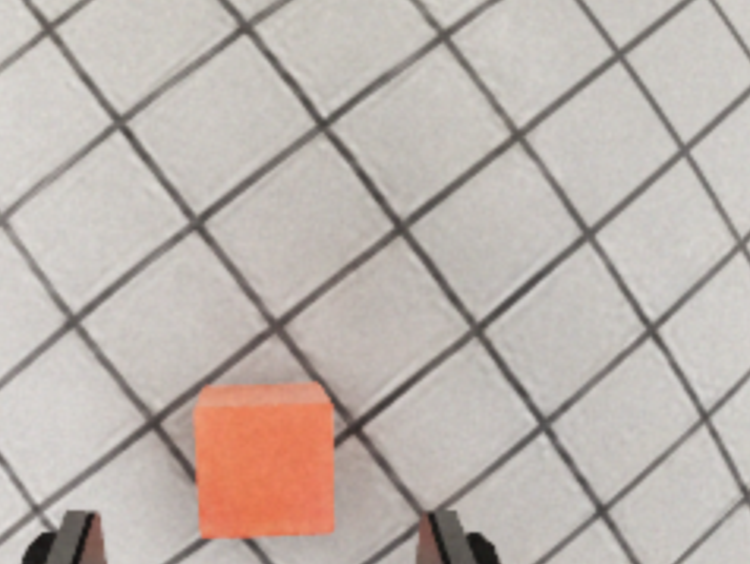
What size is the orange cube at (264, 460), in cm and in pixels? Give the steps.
Real size ≈ 3.5 cm
Edge pixels: (196, 460), (334, 460)
Size in pixels = 334 - 196 = 138 px
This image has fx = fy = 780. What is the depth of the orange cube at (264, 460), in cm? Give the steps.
Depth = focal length · real size / size in pixels = 780 · 3.5 / 138 = 19.8 cm
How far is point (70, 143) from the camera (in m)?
0.23
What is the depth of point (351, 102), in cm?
22.5
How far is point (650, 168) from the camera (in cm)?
22.8
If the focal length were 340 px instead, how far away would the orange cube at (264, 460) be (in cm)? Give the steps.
Depth = focal length · real size / size in pixels = 340 · 3.5 / 138 = 8.6 cm
